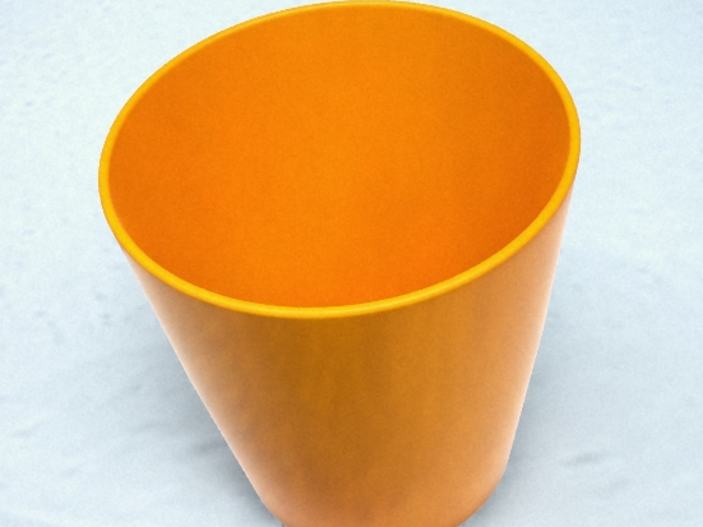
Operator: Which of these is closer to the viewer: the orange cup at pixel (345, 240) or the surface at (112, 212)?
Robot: the surface at (112, 212)
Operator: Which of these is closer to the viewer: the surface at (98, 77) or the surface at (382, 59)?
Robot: the surface at (382, 59)
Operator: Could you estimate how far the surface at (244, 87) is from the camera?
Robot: 9.4 inches
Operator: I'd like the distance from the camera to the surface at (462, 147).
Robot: 9.6 inches
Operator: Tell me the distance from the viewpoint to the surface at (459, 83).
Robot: 9.3 inches
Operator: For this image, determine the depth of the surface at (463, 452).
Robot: 8.8 inches
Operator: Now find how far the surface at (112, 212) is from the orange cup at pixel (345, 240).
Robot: 2.8 inches
